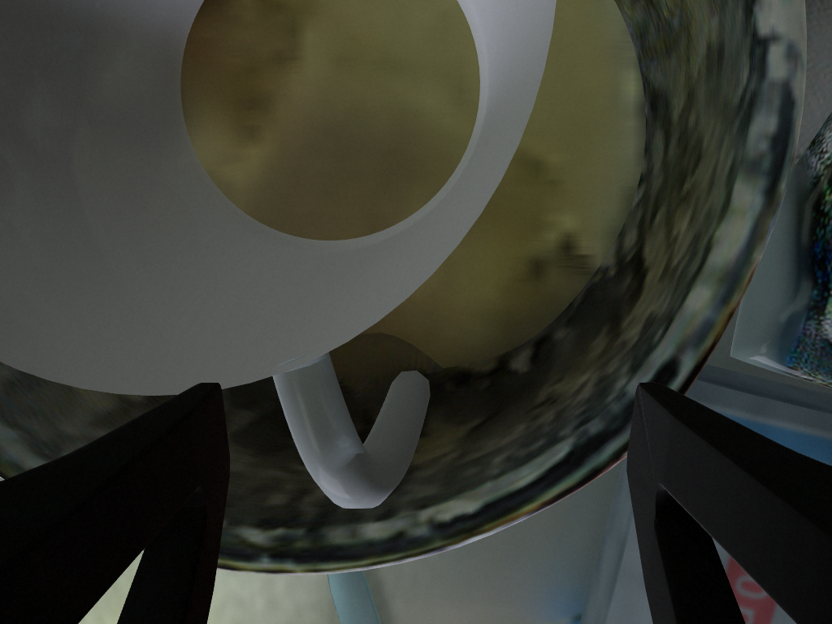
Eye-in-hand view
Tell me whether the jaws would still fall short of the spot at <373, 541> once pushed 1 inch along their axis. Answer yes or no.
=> yes
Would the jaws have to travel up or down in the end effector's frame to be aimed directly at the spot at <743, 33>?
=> up
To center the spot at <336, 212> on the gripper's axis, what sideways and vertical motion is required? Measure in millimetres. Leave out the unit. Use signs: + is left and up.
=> (29, -58)
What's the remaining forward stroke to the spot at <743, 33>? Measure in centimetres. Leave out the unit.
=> 12.4
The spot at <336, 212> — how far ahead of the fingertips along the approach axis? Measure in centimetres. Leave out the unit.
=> 20.5
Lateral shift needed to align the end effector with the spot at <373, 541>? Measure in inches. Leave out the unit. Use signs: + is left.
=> 0.5
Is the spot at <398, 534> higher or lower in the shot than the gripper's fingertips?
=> lower
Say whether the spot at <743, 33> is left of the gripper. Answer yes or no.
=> no
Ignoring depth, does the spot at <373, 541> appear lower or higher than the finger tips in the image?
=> lower
